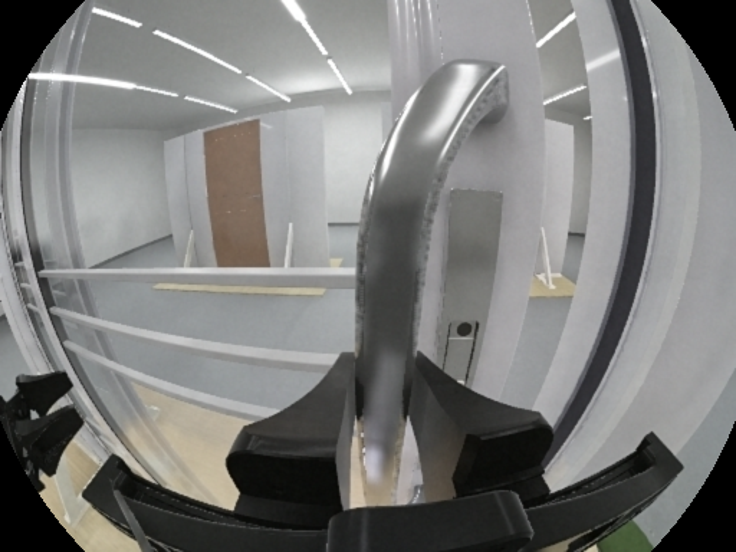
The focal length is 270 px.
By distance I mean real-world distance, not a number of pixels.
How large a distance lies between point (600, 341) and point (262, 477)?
0.848 ft

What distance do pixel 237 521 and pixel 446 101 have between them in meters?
0.124

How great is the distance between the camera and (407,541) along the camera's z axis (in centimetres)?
1.6

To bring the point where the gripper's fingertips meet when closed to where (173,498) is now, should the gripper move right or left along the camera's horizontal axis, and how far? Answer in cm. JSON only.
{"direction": "left", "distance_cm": 5.7}

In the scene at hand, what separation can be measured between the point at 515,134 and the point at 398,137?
0.081m

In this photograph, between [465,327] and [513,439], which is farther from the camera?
[465,327]

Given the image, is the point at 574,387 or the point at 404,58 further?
the point at 574,387

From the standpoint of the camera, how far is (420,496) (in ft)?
0.662

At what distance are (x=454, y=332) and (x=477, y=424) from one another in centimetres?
10.1

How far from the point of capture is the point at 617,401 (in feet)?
0.499

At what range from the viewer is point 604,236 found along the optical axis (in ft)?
0.538

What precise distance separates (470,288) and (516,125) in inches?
3.43

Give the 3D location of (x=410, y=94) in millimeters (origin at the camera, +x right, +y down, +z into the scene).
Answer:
(20, -85, 107)

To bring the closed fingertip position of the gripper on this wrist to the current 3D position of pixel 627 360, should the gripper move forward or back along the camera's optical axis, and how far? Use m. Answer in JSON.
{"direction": "forward", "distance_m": 0.021}

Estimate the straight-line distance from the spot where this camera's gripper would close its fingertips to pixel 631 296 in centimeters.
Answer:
19.6

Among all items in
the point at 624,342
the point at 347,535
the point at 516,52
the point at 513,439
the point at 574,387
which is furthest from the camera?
the point at 574,387

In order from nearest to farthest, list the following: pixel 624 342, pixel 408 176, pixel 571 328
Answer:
pixel 408 176 < pixel 624 342 < pixel 571 328

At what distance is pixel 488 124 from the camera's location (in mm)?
107

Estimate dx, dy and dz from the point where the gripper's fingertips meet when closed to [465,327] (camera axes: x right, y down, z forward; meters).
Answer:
(0.049, -0.013, 0.029)

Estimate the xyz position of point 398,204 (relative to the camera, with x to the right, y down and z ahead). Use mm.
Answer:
(8, -19, 69)

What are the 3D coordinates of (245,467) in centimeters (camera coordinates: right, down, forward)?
(-2.5, 3.8, 4.1)

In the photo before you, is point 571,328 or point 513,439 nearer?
point 513,439

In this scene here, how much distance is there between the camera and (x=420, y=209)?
69 mm

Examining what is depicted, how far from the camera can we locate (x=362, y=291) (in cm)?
7.8

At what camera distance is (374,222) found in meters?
0.071

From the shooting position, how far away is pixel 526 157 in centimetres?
11.0
